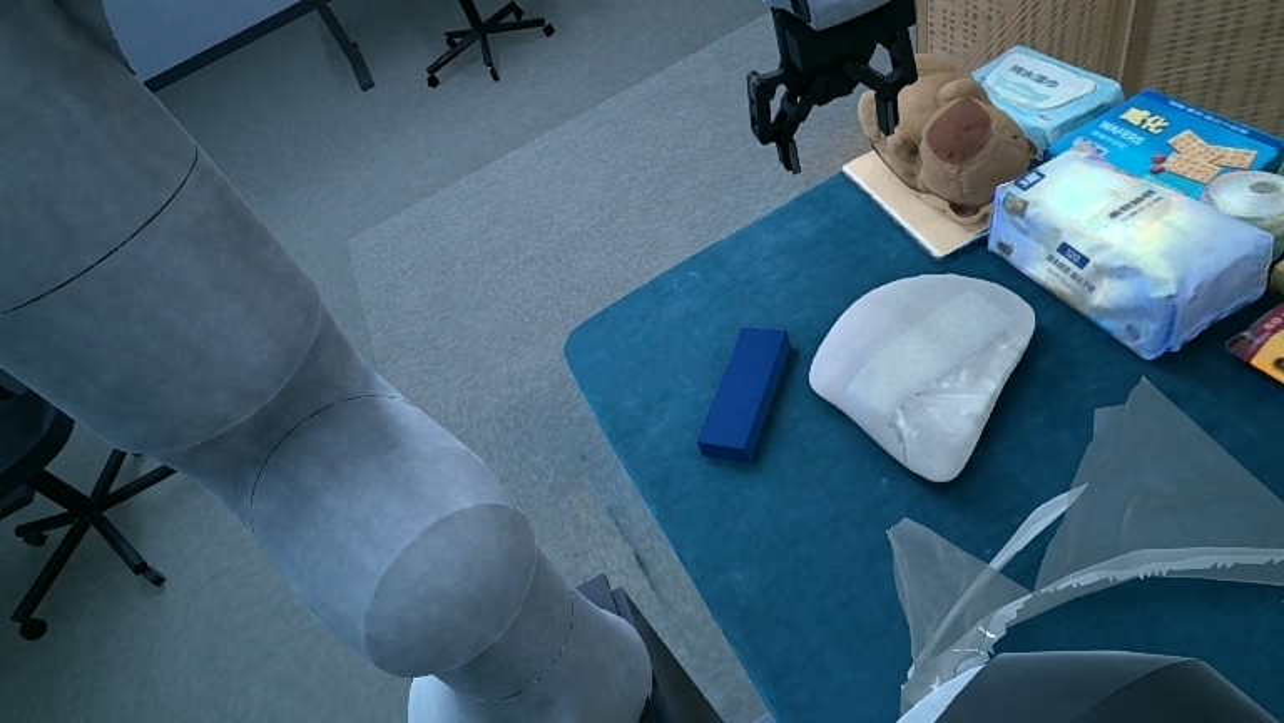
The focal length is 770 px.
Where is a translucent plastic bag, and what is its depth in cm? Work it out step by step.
Position in the image: (1139, 514)
Edges: (898, 589), (1245, 469)
Apparent size = √((1245 − 898)² + (589 − 469)²) = 367 px
Real size ≈ 24.2 cm
Depth = focal length × real size / apparent size = 770 × 24.2 / 367 = 50.8 cm
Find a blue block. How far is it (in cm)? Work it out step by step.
Position in the image: (719, 432)
Edges: (719, 383), (770, 402)
Apparent size = √((770 − 719)² + (402 − 383)²) = 54 px
Real size ≈ 5.6 cm
Depth = focal length × real size / apparent size = 770 × 5.6 / 54 = 79.9 cm
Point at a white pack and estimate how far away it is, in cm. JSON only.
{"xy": [928, 362], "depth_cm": 72.6}
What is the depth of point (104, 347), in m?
0.277
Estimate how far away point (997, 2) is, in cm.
141.2
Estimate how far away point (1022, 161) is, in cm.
81.1
